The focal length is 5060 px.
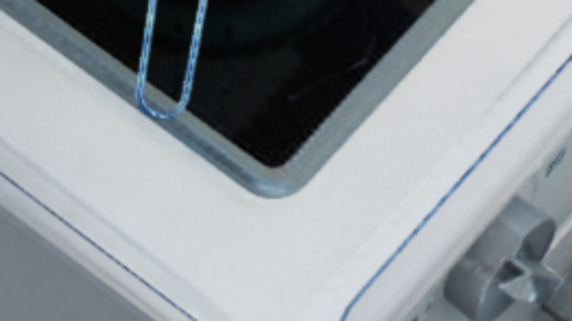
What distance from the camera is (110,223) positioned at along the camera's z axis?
5.059 feet

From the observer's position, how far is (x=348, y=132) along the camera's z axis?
1551 mm

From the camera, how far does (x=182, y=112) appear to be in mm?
1553

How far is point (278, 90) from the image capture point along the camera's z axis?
5.105 feet

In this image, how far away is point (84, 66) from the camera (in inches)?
61.56

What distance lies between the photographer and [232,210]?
1.543 m

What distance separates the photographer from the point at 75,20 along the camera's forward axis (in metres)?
1.569

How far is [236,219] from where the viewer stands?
1.542 m

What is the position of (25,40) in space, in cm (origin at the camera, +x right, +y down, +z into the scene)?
(-8.1, -3.7, 157.1)

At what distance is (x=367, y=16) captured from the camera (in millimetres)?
1567

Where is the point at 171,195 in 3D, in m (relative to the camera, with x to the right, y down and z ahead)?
(-0.035, 0.011, 1.546)
